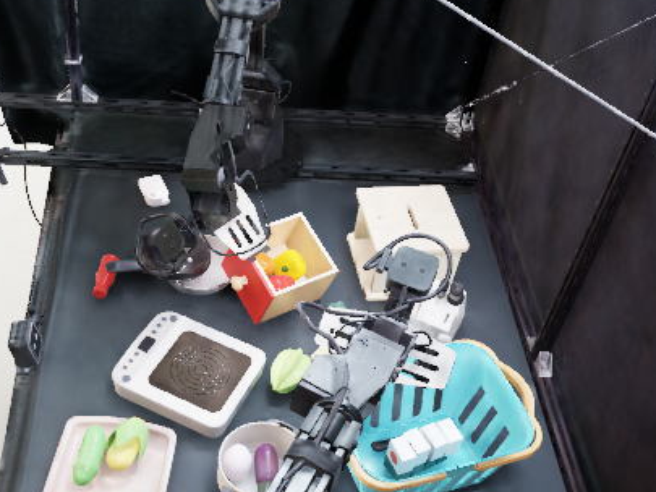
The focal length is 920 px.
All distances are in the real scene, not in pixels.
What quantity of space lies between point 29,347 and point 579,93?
2.775 feet

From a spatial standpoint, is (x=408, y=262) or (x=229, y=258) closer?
(x=408, y=262)

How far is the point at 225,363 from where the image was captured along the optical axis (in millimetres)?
1278

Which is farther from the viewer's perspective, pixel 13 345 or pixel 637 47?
pixel 13 345

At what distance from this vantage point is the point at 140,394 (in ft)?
4.009

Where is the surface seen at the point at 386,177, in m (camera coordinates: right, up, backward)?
(0.105, 0.124, -1.670)

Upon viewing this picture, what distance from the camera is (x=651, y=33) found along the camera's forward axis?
1.118 m

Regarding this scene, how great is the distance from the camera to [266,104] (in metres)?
1.561

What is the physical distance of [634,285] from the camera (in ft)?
3.719

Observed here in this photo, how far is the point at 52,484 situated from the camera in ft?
3.700

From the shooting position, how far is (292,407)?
0.807 m

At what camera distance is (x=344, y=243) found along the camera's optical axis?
1.538 m

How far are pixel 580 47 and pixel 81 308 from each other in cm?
81.6

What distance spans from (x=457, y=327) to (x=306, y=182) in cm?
40.3

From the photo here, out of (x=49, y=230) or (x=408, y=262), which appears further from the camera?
(x=49, y=230)

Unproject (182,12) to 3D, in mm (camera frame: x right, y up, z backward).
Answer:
(-259, 415, -1629)

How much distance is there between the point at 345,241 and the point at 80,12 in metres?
0.620
